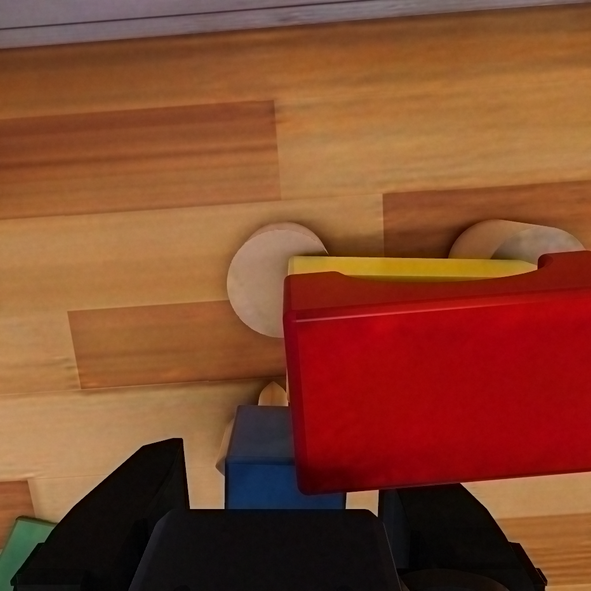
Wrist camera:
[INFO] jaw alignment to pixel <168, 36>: 3.4 centimeters left; 12.0 centimeters up.
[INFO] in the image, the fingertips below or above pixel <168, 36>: Below.
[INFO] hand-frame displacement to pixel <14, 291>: 8.9 centimeters left; 4.3 centimeters up; 3.6 centimeters forward.
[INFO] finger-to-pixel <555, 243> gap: 9.4 centimeters.
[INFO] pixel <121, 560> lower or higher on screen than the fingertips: Lower.
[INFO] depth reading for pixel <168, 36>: 13.8 centimeters.
